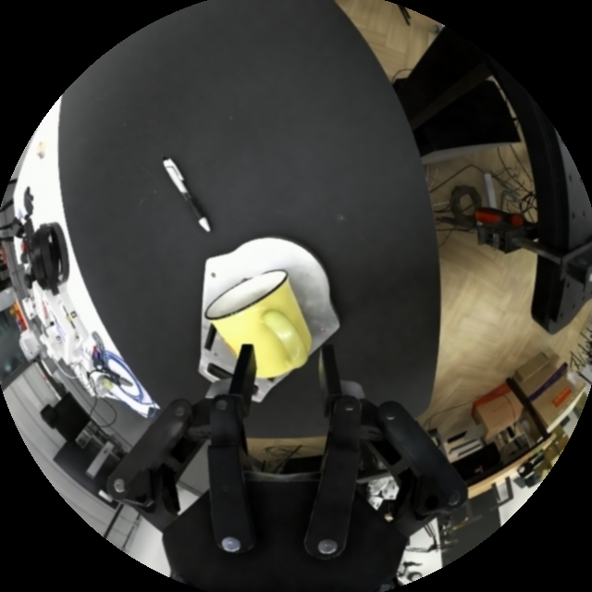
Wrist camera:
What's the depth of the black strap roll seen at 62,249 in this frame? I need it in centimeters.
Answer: Approximately 31.3 centimeters
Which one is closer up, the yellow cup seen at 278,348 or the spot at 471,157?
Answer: The yellow cup seen at 278,348
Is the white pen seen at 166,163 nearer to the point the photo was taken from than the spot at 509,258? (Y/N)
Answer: Y
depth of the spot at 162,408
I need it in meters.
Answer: Approximately 0.468 meters
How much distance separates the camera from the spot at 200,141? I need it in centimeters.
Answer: Approximately 20.8 centimeters
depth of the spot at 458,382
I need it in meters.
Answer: Approximately 1.215 meters
